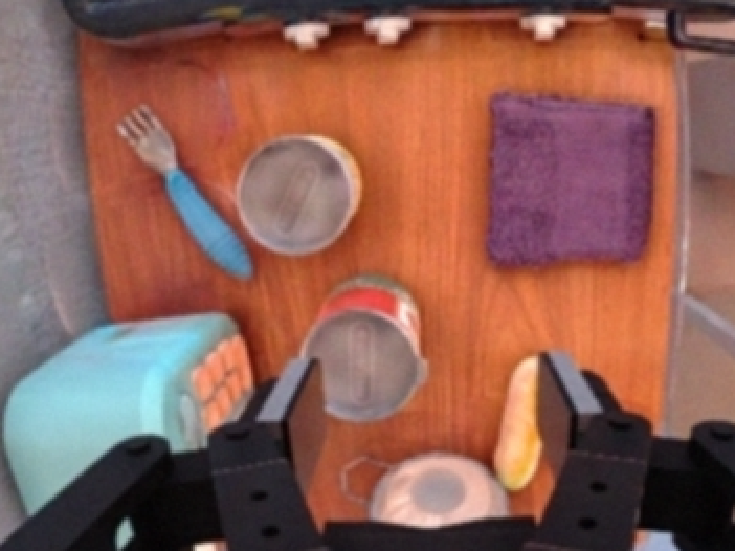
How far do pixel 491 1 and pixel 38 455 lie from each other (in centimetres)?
34.2

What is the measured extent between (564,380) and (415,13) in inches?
10.97

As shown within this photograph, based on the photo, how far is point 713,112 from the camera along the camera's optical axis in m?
0.78

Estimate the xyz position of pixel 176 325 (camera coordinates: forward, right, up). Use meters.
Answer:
(0.374, -0.116, -0.029)

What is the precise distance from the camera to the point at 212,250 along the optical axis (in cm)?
40.0

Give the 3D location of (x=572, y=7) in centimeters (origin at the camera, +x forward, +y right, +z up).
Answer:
(33.1, 11.3, 15.6)

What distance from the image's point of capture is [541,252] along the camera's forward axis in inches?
15.23

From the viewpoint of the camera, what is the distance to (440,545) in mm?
80

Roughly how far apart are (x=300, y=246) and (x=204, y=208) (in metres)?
0.08

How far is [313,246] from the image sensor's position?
361mm

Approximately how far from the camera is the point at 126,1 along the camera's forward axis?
1.117 ft

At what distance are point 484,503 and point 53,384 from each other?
0.30m

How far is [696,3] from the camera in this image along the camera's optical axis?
316 millimetres

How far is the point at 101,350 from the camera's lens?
1.137ft
